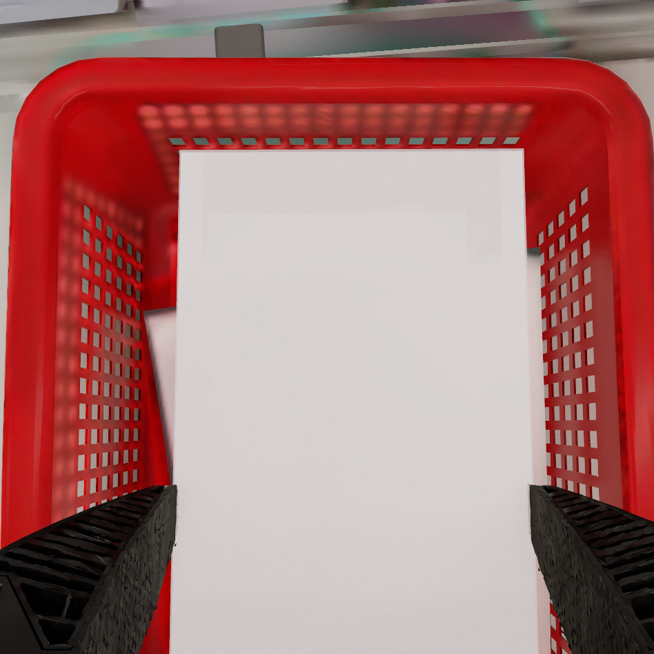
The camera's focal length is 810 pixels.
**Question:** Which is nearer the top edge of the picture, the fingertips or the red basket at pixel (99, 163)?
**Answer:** the red basket at pixel (99, 163)

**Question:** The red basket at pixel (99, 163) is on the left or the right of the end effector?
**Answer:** left

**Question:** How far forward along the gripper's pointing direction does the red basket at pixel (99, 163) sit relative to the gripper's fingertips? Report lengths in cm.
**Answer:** 7.3 centimetres

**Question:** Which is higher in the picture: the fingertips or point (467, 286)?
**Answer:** point (467, 286)

